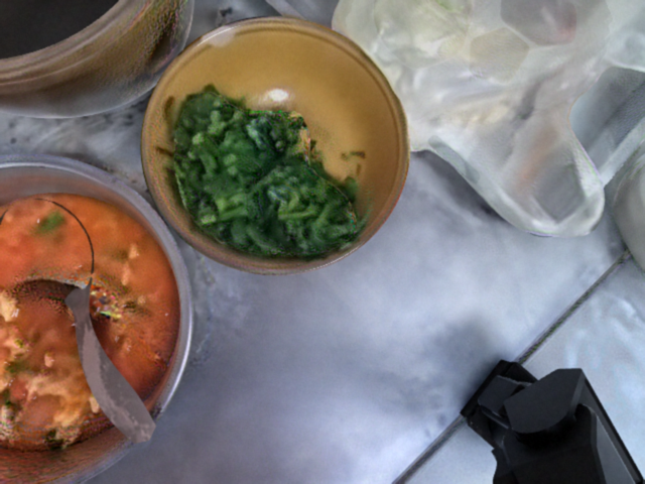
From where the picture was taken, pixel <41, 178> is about 13.8 inches away.
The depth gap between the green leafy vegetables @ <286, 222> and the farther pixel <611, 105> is 3.9 inches.
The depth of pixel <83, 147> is 15.8 inches.
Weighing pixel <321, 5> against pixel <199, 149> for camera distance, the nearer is pixel <199, 149>.
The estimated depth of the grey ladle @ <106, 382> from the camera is 12.4 inches.
